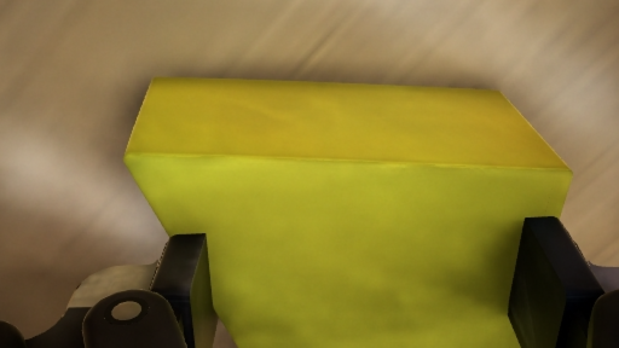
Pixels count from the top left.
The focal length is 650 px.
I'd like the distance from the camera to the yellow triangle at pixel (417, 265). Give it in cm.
12
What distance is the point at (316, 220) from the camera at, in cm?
11
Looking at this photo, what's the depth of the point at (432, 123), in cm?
12
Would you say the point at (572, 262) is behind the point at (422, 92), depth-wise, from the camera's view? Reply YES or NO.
NO.
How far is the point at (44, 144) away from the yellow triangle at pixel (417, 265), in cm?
8
